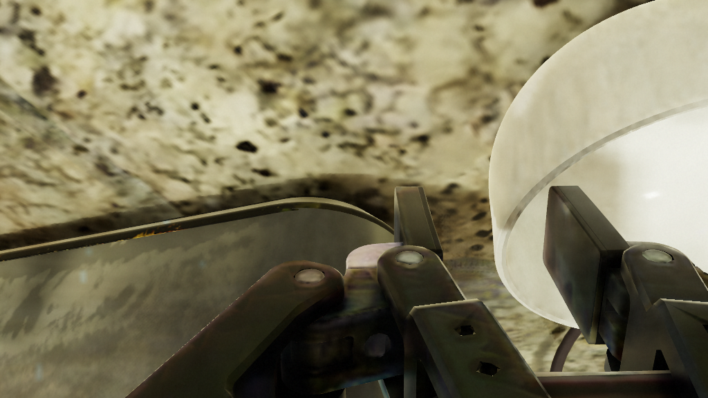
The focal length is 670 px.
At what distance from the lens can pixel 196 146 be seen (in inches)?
9.23

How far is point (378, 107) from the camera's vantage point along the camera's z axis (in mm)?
219

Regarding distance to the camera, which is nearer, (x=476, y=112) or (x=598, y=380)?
(x=598, y=380)

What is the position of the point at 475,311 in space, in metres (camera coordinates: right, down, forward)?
(0.018, 0.016, 0.098)

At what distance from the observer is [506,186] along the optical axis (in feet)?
0.561

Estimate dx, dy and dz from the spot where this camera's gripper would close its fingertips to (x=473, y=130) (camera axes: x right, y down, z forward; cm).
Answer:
(0.8, -2.9, 5.8)

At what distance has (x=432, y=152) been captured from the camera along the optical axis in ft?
0.776

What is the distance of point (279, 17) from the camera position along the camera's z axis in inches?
7.55

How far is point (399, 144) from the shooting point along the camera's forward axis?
0.766 feet

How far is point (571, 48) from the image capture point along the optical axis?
0.168 m

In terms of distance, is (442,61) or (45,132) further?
(45,132)

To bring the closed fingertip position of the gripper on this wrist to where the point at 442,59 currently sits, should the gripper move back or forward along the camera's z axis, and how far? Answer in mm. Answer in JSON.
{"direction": "forward", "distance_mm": 34}

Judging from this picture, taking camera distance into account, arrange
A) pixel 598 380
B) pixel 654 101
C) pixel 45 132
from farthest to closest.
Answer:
1. pixel 45 132
2. pixel 654 101
3. pixel 598 380

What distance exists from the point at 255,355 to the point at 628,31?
4.58 inches

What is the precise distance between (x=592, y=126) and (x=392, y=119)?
3.40 inches

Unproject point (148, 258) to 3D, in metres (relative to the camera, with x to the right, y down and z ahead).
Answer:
(-0.072, 0.021, 0.235)

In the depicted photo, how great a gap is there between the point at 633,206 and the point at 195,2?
0.159m

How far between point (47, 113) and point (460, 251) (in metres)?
0.168

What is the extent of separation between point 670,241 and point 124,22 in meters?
0.189

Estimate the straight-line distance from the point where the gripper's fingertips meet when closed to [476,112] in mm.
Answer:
63

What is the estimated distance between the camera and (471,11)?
7.47 inches

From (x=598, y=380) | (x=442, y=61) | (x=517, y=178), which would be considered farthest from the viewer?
(x=442, y=61)

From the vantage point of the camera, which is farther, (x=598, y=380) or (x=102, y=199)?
(x=102, y=199)

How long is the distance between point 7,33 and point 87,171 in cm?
6.2

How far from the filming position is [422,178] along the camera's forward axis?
24.8 centimetres

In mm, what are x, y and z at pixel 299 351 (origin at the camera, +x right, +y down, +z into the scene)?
(-10, 27, 119)

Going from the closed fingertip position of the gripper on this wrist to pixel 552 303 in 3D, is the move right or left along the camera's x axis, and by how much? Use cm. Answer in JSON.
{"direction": "right", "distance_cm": 2.8}
